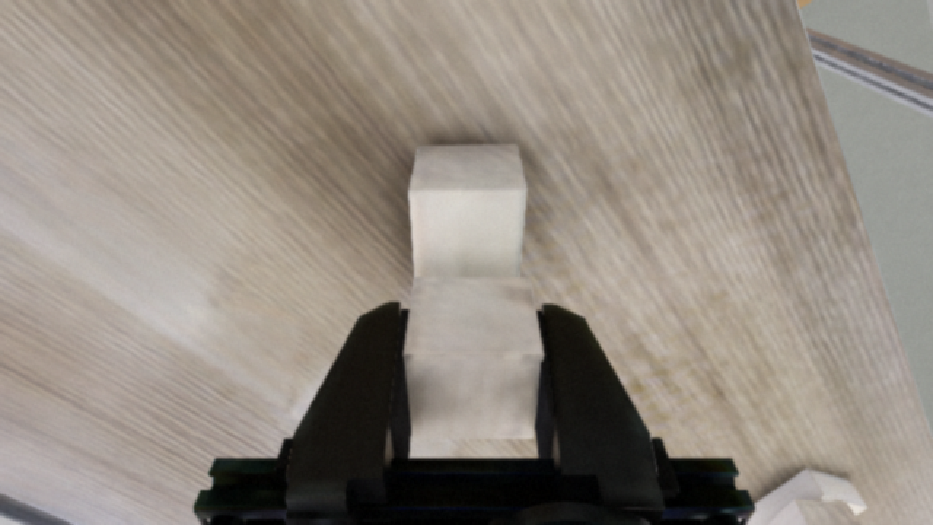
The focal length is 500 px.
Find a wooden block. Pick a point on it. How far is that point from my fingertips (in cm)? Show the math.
Where the fingertips would meet: pixel (472, 338), depth: about 13.0 cm
Wooden block: pixel (462, 333), depth: about 11.2 cm
Ahead = object depth - fingertip depth = 11.2 - 13.0 = -1.8 cm
Right of the fingertips: about -0.2 cm
Down from the fingertips: about -0.4 cm
Total distance = sqrt(ahead^2 + right^2 + down^2) = sqrt((-1.8)^2 + (-0.2)^2 + (-0.4)^2) = 1.9 cm
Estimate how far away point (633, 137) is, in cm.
14.9
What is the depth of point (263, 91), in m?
0.141
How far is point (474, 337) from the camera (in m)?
0.111
